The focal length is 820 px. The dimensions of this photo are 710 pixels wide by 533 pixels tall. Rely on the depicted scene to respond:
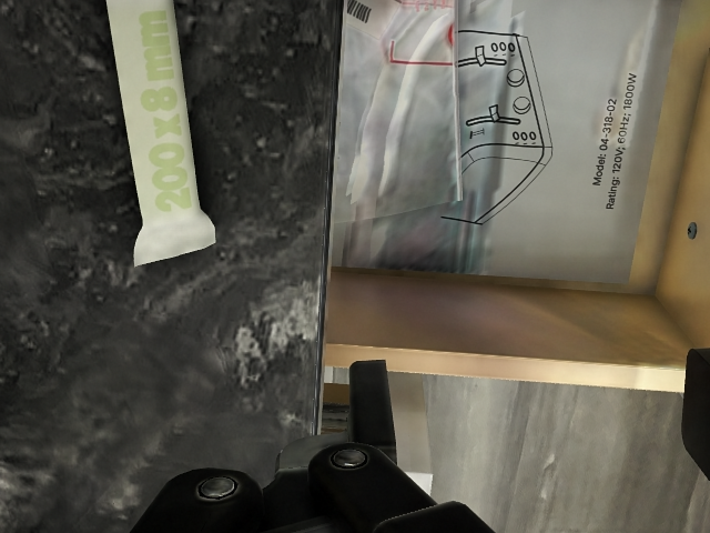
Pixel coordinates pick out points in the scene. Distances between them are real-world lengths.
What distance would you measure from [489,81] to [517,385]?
3.023 feet

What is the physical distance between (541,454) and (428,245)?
96.3 centimetres

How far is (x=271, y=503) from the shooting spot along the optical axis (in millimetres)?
117

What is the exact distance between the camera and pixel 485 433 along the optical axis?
4.165ft

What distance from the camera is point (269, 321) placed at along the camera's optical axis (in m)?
0.256

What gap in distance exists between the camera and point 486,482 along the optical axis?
1303 mm

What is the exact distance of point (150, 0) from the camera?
0.211 m

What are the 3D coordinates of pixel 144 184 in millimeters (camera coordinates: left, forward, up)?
(58, 225, 23)

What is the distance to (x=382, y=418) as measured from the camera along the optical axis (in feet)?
0.441

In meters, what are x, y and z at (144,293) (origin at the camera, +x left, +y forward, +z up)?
(0.065, 0.254, -0.008)

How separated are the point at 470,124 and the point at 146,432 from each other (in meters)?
0.206

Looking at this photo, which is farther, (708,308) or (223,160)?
(708,308)

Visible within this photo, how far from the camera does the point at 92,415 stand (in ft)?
0.887

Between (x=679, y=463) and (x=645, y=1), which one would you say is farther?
(x=679, y=463)

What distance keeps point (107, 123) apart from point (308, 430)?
0.116 metres

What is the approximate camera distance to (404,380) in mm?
405

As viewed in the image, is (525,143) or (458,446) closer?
(525,143)

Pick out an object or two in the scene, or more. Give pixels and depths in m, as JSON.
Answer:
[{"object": "white wrapped straw", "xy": [171, 169], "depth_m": 0.226}]
